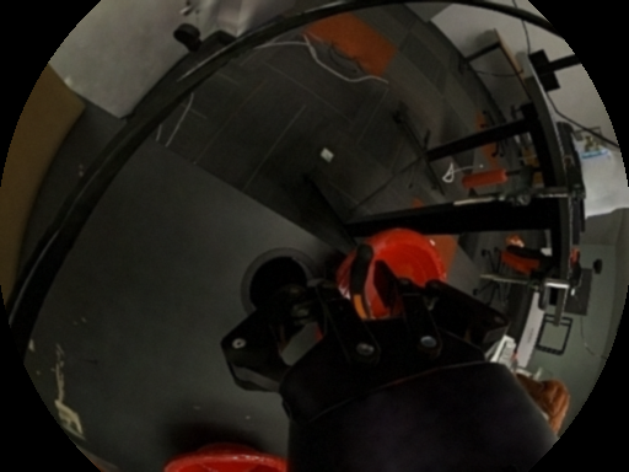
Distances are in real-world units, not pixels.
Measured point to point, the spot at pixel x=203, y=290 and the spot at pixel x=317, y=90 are one hundred eighteen centimetres apart.
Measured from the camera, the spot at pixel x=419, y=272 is twenty-four centimetres away.
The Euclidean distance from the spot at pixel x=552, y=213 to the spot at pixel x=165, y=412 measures sixty-six centimetres.
